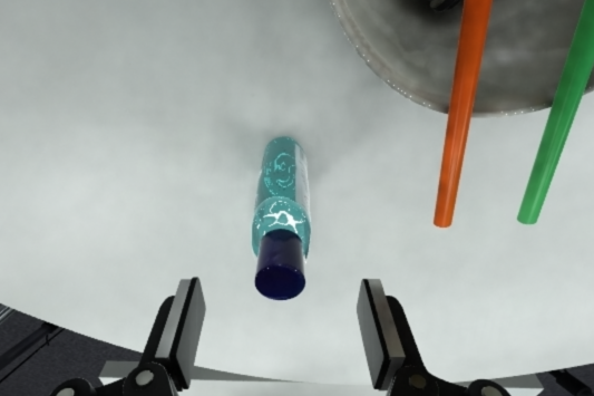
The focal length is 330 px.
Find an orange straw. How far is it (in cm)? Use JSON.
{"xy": [466, 95], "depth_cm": 11.9}
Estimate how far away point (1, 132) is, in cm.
22.2
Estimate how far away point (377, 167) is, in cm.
23.5
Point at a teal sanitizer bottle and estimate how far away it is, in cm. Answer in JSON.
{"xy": [275, 194], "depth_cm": 16.0}
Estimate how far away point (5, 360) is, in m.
0.618
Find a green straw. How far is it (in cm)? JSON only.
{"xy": [566, 97], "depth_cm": 12.0}
